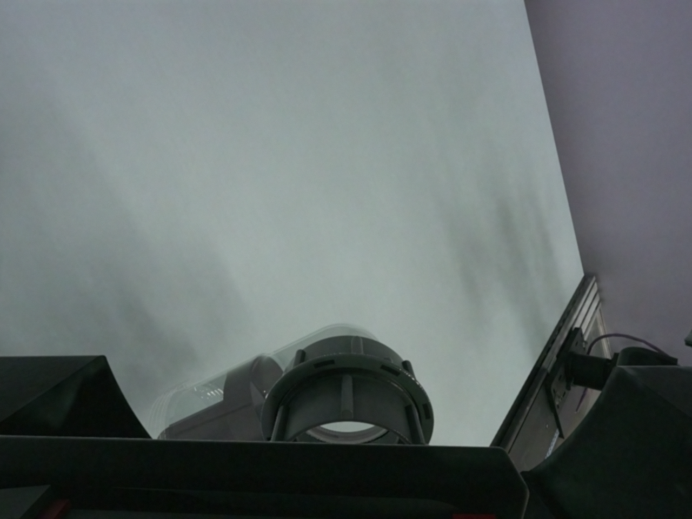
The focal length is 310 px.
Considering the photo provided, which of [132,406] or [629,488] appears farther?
[132,406]

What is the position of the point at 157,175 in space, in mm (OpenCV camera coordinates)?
(-126, -56, 207)

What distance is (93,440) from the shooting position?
0.076ft

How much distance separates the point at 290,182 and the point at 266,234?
52 millimetres

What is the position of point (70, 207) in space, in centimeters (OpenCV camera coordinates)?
(-16.0, -3.0, 18.0)

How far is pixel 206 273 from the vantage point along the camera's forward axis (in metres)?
0.223

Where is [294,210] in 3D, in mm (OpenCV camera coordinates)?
(-45, -43, 270)

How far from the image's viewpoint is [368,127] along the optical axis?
32.9cm

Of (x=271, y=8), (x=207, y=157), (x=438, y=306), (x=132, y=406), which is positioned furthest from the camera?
(x=438, y=306)

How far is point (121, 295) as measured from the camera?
7.57 inches

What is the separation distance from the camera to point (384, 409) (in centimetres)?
10.3

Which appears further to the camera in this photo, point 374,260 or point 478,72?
point 478,72

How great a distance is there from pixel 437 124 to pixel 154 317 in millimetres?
384

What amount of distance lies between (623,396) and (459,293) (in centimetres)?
40.5

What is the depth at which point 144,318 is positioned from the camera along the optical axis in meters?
0.199

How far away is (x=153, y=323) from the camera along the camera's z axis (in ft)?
0.663

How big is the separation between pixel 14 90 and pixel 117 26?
72 mm

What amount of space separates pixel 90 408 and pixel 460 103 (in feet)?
1.678

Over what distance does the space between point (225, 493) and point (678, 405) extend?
40 millimetres

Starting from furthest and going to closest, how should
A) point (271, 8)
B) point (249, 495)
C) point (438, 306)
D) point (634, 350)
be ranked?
point (634, 350) → point (438, 306) → point (271, 8) → point (249, 495)

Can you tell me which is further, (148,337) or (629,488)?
(148,337)

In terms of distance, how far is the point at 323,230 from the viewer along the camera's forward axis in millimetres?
287

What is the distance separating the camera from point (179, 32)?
0.220m
